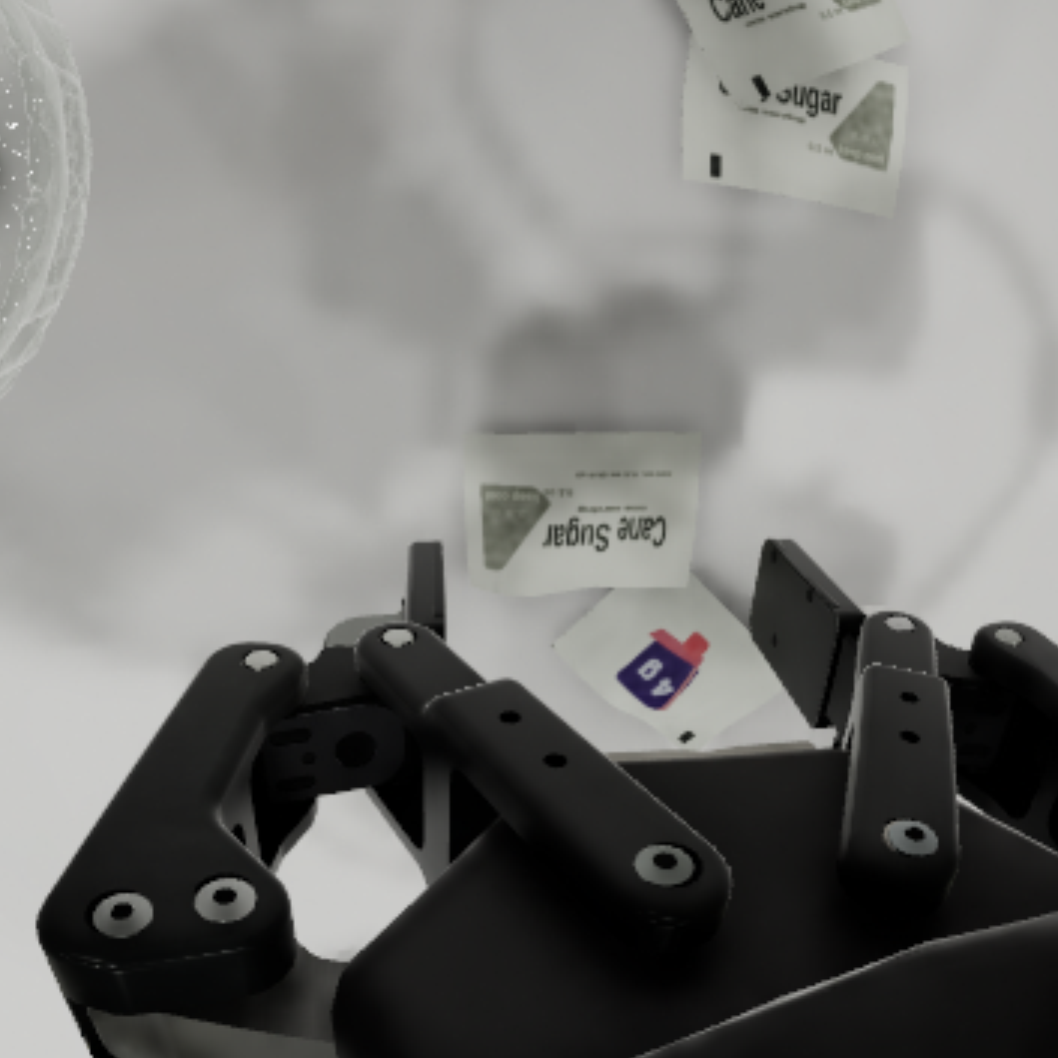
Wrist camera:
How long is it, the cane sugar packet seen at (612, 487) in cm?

around 5.4 cm

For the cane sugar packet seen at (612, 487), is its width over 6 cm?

no

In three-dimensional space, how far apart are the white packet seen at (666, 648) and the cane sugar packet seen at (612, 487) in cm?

around 4.4 cm

